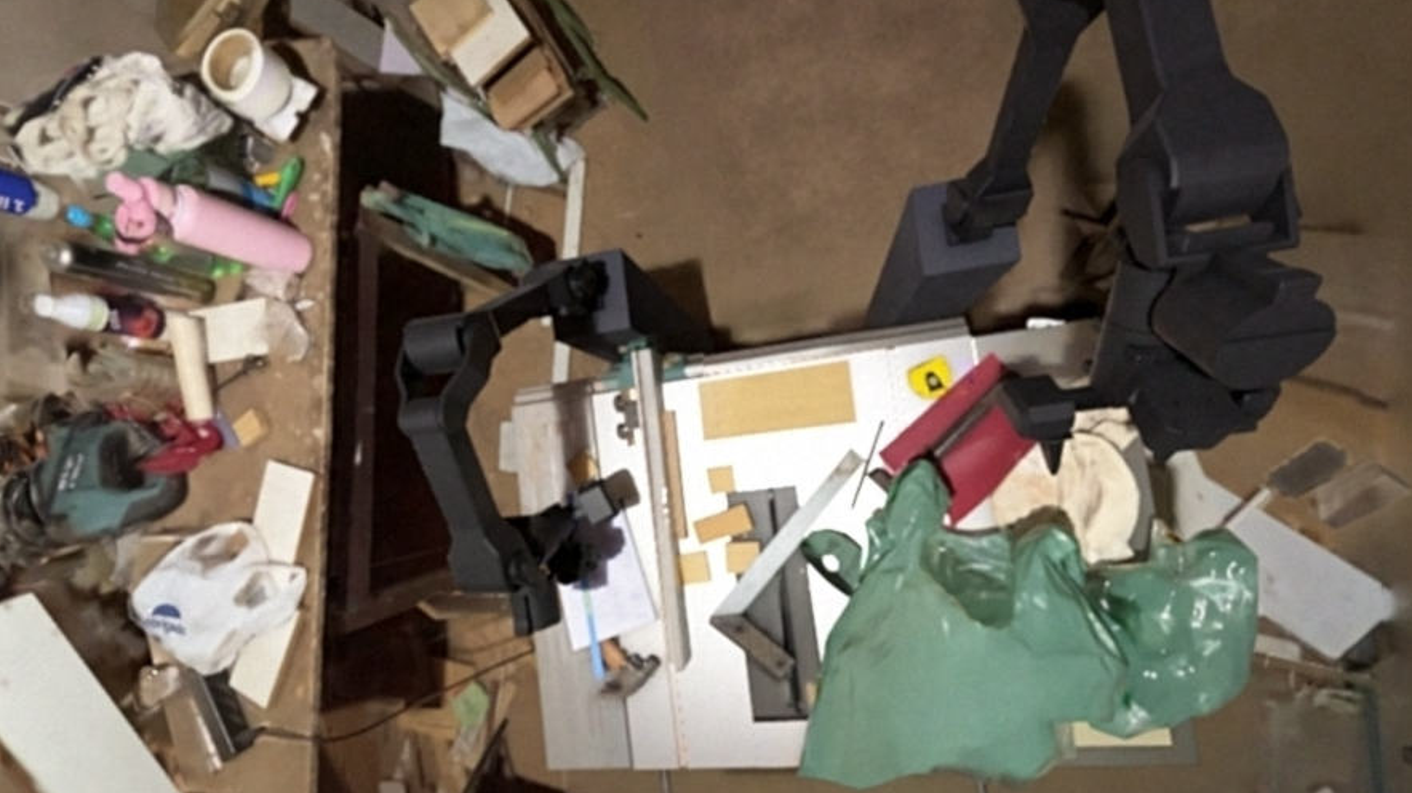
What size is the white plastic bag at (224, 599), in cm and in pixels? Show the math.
True size ≈ 19.9 cm
Endpoints: (175, 550), (257, 632)
Apparent size = sqrt((257 - 175)^2 + (632 - 550)^2) = 116 px
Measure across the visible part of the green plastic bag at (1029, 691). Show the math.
True size ≈ 31.3 cm
Endpoints: (1008, 789), (1065, 527)
Apparent size = sqrt((1065 - 1008)^2 + (789 - 527)^2) = 268 px
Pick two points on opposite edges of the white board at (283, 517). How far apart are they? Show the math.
True size ≈ 18.8 cm
Endpoints: (273, 560), (297, 465)
Apparent size = sqrt((297 - 273)^2 + (560 - 465)^2) = 98 px
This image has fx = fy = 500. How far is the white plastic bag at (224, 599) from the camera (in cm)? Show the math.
Distance from the camera = focal length * true size / apparent size = 500 * 19.9 / 116 = 85.8 cm
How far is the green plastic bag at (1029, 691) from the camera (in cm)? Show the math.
Distance from the camera = focal length * true size / apparent size = 500 * 31.3 / 268 = 58.4 cm
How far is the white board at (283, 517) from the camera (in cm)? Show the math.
Distance from the camera = focal length * true size / apparent size = 500 * 18.8 / 98 = 95.9 cm
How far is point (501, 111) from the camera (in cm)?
142.0
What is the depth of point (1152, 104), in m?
0.327
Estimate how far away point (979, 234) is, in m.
0.717
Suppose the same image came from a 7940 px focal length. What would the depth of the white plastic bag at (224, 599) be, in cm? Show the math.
Distance from the camera = focal length * true size / apparent size = 7940 * 19.9 / 116 = 1362.1 cm
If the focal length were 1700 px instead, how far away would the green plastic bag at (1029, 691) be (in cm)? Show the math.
Distance from the camera = focal length * true size / apparent size = 1700 * 31.3 / 268 = 198.5 cm
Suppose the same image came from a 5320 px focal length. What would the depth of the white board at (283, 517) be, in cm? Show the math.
Distance from the camera = focal length * true size / apparent size = 5320 * 18.8 / 98 = 1020.6 cm
